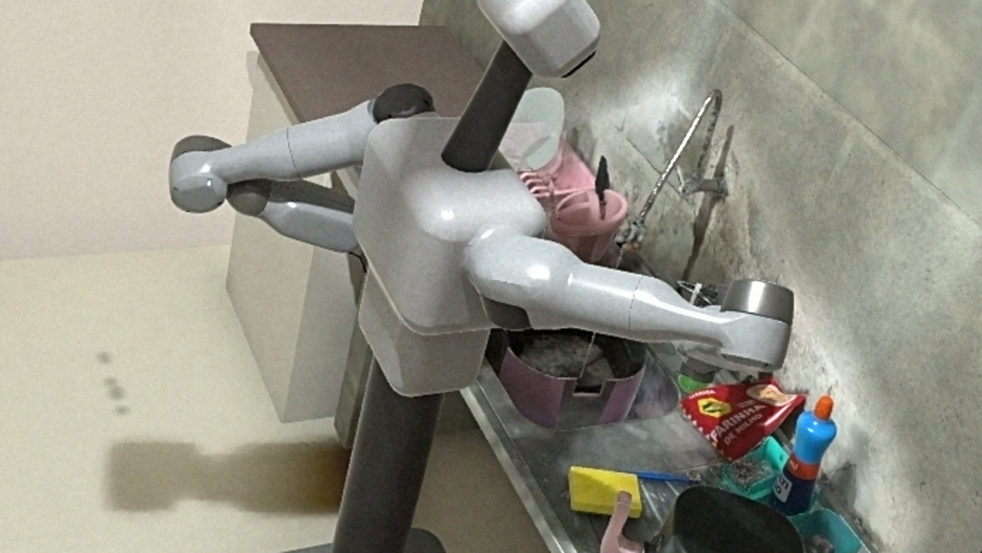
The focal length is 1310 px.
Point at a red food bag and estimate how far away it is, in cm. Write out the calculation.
Pixel: (743, 410)
Endpoints: (705, 436), (768, 377)
Size in pixels = √((768 - 705)² + (436 - 377)²) = 86 px
True size ≈ 16.3 cm
Distance from the camera = focal length · true size / size in pixels = 1310 · 16.3 / 86 = 248.3 cm
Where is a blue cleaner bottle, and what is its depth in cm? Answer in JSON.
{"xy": [807, 463], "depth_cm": 216.2}
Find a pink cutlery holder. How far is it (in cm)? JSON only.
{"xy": [582, 234], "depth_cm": 270.1}
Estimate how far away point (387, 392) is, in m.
2.106
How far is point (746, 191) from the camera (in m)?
2.507
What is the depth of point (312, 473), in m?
3.229
